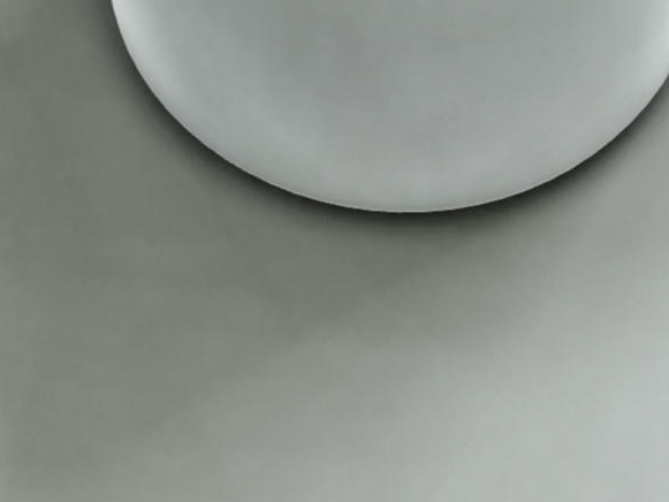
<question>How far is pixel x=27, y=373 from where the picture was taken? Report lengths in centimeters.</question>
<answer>Estimated at 62.6 centimeters.</answer>
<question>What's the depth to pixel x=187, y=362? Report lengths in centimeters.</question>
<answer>Pixel x=187, y=362 sits about 62.6 centimeters away.</answer>
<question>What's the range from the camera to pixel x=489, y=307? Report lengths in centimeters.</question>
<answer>Estimated at 62.8 centimeters.</answer>
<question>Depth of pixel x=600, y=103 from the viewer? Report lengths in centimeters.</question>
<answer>Its depth is about 61.8 centimeters.</answer>
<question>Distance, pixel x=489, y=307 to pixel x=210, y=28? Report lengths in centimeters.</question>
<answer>I'd say 6.3 centimeters.</answer>
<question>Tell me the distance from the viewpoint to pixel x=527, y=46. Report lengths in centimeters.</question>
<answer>It's about 58.5 centimeters away.</answer>
